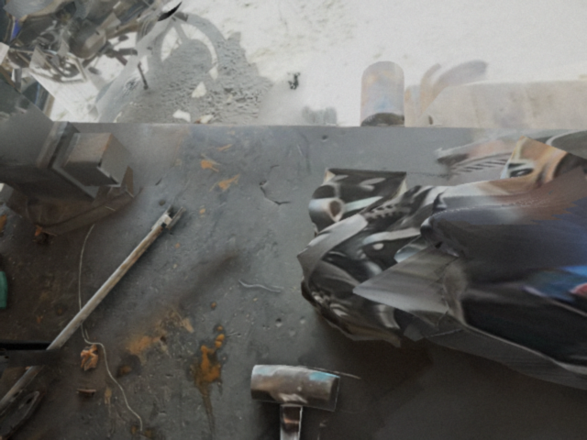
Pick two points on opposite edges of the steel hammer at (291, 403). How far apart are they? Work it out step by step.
Actual size ≈ 10.6 cm
Edges: (252, 397), (334, 410)
Size in the image = √((334 - 252)² + (410 - 397)²) = 83 px
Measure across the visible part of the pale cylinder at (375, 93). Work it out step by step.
Actual size ≈ 13.4 cm
Edges: (360, 93), (404, 93)
Size in the image = 404 - 360 = 44 px
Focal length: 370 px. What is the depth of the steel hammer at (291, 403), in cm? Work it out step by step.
Depth = focal length · actual size / size in the image = 370 · 10.6 / 83 = 47.3 cm
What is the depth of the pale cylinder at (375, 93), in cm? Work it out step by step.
Depth = focal length · actual size / size in the image = 370 · 13.4 / 44 = 112.7 cm
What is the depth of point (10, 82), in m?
0.63
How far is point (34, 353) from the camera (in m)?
0.53
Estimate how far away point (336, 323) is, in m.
0.47
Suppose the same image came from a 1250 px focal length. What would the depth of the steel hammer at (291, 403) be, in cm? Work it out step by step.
Depth = focal length · actual size / size in the image = 1250 · 10.6 / 83 = 159.6 cm
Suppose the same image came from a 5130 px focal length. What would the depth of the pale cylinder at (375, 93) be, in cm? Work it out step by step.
Depth = focal length · actual size / size in the image = 5130 · 13.4 / 44 = 1562.3 cm
